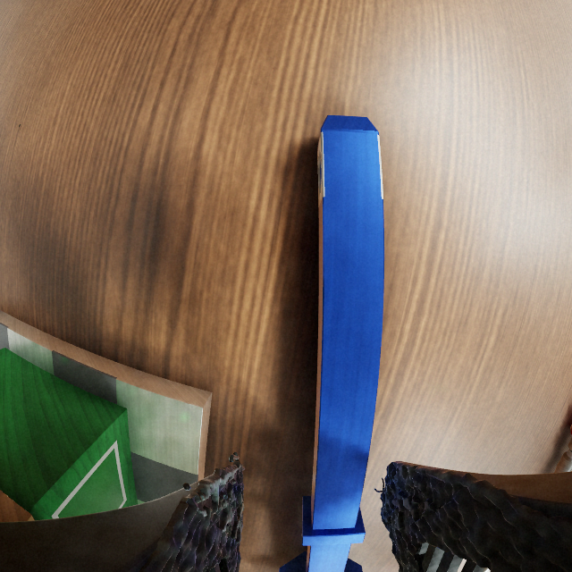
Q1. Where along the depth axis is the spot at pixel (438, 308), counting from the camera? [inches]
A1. 3.2

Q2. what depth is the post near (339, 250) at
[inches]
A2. 2.5

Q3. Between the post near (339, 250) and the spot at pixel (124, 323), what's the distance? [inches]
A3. 2.8

